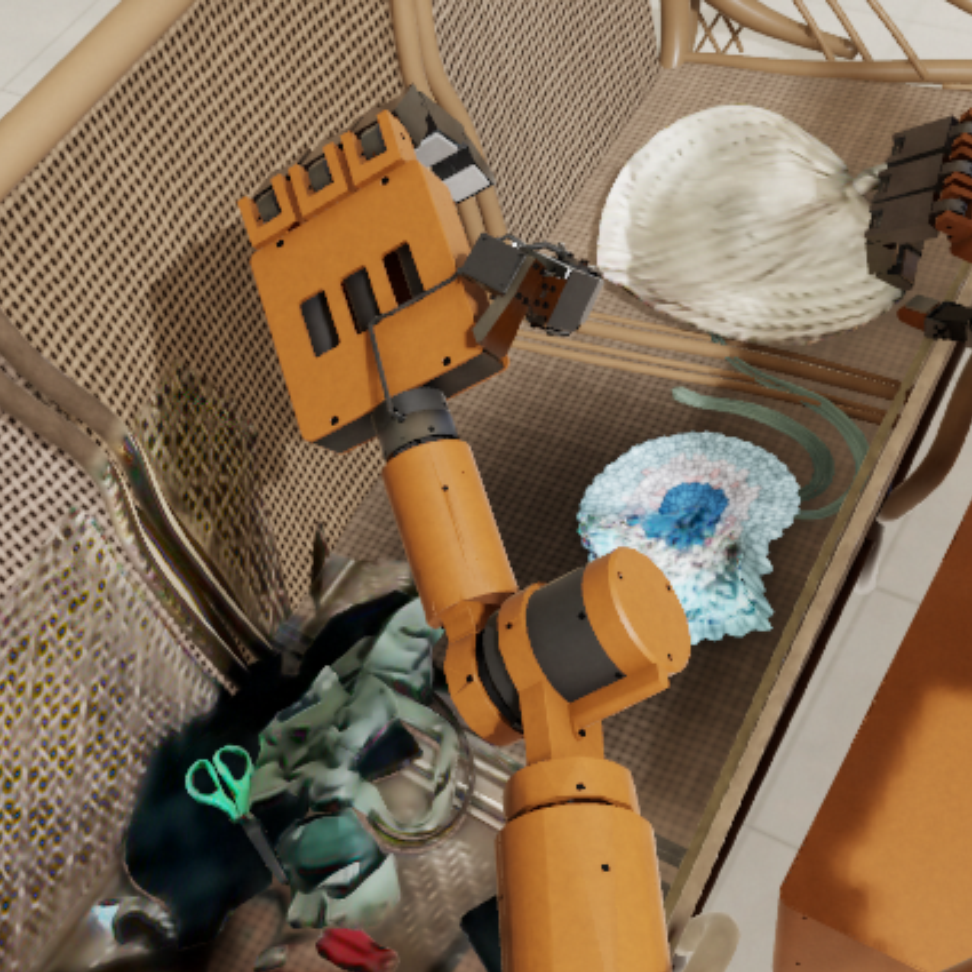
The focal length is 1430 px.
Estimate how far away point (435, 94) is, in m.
1.256
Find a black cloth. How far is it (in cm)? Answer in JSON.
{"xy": [193, 861], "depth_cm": 112.3}
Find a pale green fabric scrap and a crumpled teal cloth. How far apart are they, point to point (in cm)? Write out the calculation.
Pale green fabric scrap: pixel (325, 696), depth ≈ 117.6 cm
Crumpled teal cloth: pixel (309, 851), depth ≈ 110.8 cm
Difference across the image ≈ 11.4 cm
Depth difference = 117.6 − 110.8 = 6.8 cm
Straight-line distance = √(difference across the image² + depth difference²) = √(11.4² + 6.8²) = 13.3 cm
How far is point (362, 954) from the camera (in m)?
1.064
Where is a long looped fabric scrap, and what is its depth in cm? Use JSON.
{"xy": [417, 719], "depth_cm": 116.6}
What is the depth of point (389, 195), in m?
0.787
